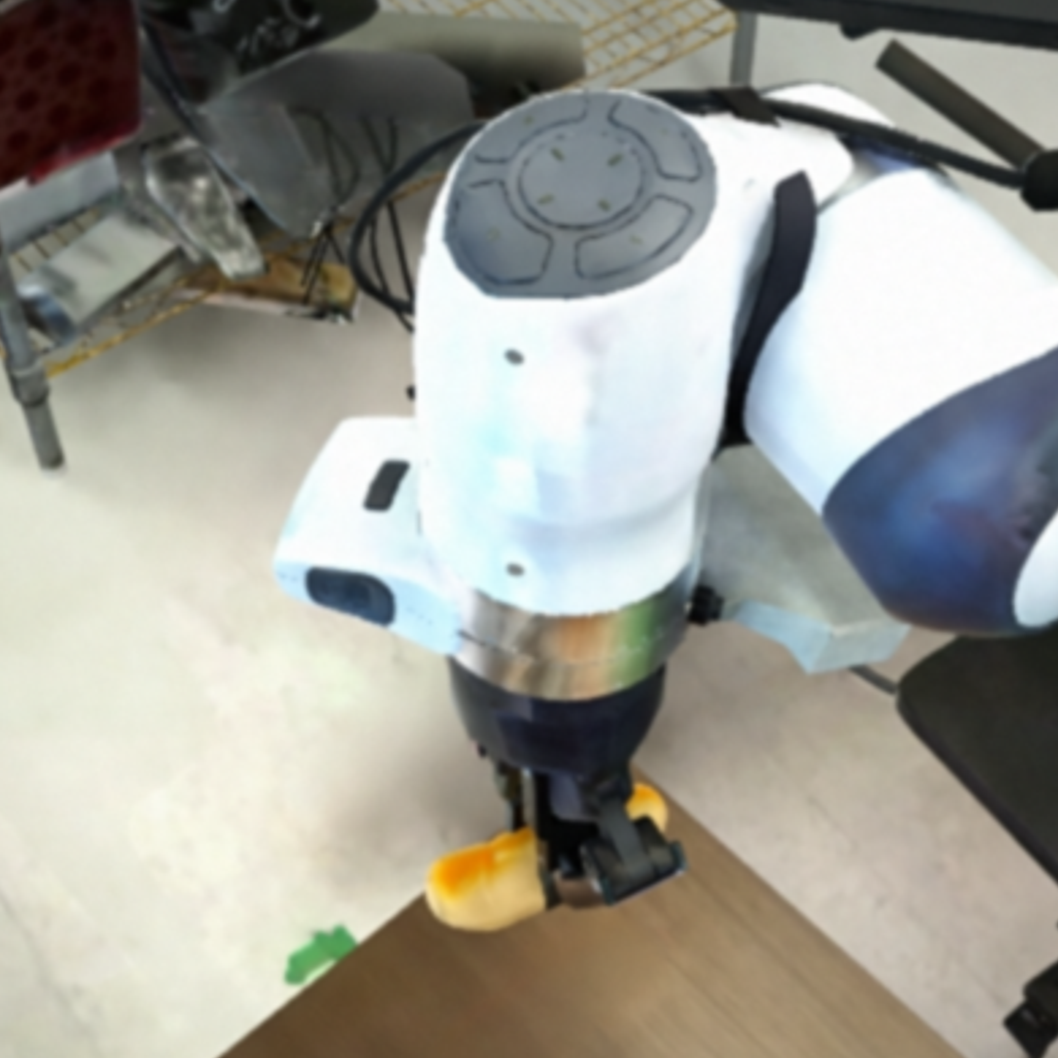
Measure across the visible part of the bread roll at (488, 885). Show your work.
Physical size ≈ 4.2 cm
Endpoints: (431, 906), (536, 868)
Size in the image = √((536 − 431)² + (906 − 868)²) = 112 px
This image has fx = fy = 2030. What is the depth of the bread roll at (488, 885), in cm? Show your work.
Depth = focal length × physical size ÷ size in the image = 2030 × 4.2 ÷ 112 = 76.1 cm
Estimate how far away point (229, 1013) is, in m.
1.644
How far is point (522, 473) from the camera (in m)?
0.544
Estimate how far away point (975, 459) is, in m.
0.521
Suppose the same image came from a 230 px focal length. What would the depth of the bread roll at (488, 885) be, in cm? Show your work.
Depth = focal length × physical size ÷ size in the image = 230 × 4.2 ÷ 112 = 8.6 cm
